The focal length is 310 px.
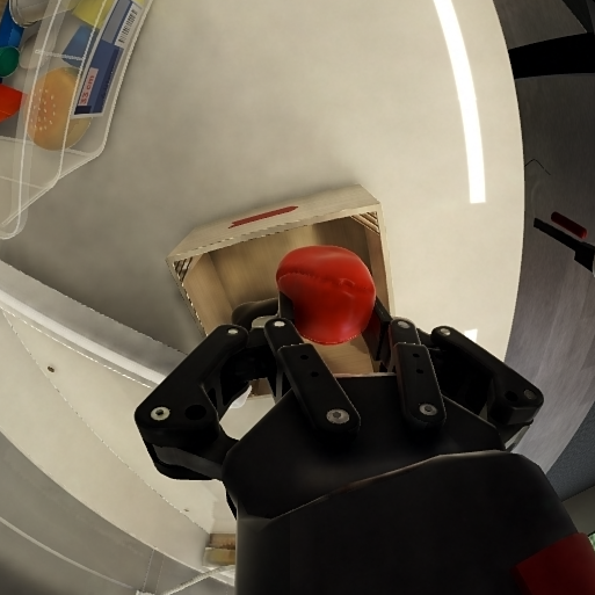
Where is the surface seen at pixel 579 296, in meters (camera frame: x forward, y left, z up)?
(1.208, -1.522, 0.048)

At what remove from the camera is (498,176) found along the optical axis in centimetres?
20.6

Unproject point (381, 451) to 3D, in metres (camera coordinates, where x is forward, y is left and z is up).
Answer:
(0.070, -0.022, -0.038)

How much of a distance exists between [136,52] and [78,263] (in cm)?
19.8

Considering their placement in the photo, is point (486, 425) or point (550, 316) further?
point (550, 316)

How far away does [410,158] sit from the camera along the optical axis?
0.21 metres

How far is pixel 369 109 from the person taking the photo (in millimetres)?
189

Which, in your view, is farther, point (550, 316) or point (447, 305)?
point (550, 316)

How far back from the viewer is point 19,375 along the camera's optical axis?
0.930 feet

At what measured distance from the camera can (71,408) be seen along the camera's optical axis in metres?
0.36

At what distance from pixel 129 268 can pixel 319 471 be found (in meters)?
0.25

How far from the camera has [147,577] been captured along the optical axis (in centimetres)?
37.8

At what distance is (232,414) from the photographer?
34.7cm

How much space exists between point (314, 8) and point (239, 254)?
19.9 cm

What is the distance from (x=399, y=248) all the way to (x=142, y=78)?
9.46 inches

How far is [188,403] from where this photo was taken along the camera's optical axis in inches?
3.14

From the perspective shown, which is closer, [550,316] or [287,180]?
[287,180]

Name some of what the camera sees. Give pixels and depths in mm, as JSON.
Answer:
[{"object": "red rounded toy", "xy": [338, 275], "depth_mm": 133}]
